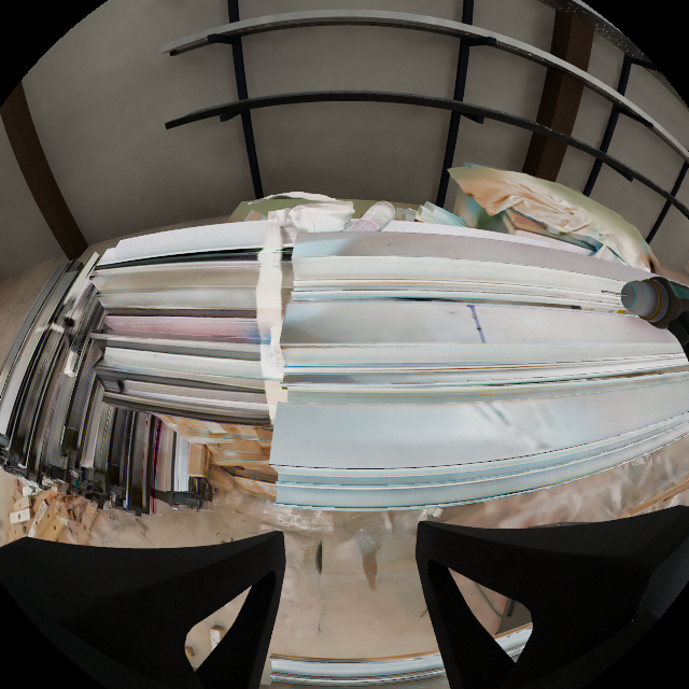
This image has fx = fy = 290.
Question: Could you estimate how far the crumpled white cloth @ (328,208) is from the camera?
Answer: 42.8 centimetres.

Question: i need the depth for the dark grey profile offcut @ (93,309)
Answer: 75.5 centimetres.

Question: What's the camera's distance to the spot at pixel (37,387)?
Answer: 58.1 centimetres.

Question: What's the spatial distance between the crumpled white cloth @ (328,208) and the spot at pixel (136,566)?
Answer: 47.6 centimetres.

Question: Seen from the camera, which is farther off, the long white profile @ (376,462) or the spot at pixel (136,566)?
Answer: The long white profile @ (376,462).

